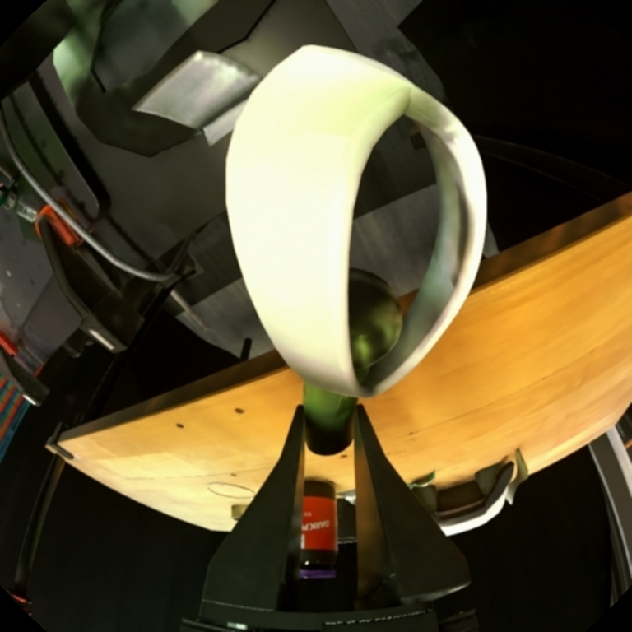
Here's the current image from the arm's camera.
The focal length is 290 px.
1. What is the depth value of pixel <85, 491> in cm?
51.0 centimeters
2. Measure the straight-line distance from pixel <137, 221> to pixel <474, 34>. Measure in cm.
72.7 centimeters
3. does pixel <310, 420> sit closer to the lens than pixel <137, 221> does
yes
4. Report the depth value at pixel <158, 225>. Measure in cm.
14.2 centimeters
5. How long would a straight line from pixel <480, 405> to pixel <310, 420> be in cm?
20.1 centimeters
6. depth from camera for pixel <480, 405>
Measure in cm.
23.0 centimeters
7. Find the depth of pixel <186, 339>. Measure in cm.
116.2 centimeters
